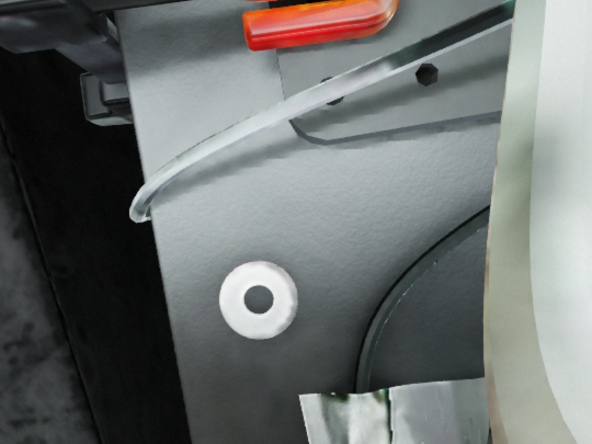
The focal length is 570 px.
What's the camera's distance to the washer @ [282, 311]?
about 16.1 centimeters
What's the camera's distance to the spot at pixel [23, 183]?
about 18.8 centimeters
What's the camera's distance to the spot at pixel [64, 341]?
about 18.5 centimeters
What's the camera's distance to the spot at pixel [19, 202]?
about 18.5 centimeters
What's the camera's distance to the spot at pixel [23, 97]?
about 20.8 centimeters
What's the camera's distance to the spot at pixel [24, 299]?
about 18.5 centimeters
